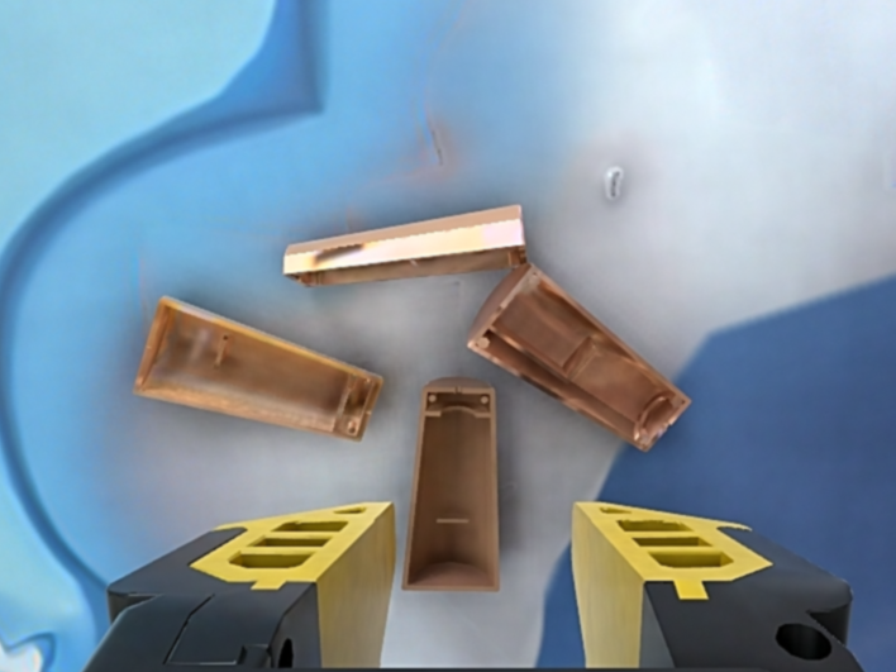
the casing at (x=447, y=560) from gripper fingertips: 0.03 m
fingertip plane to the surface at (x=80, y=289): 0.02 m
the surface at (x=727, y=71) left/right of gripper: Right
the surface at (x=25, y=404) forward offset from the fingertips along the gripper's axis: 0.02 m
sideways move to the surface at (x=25, y=404): Left: 0.10 m
claw alignment to the surface at (x=80, y=289): Left: 0.09 m, then up: 0.05 m
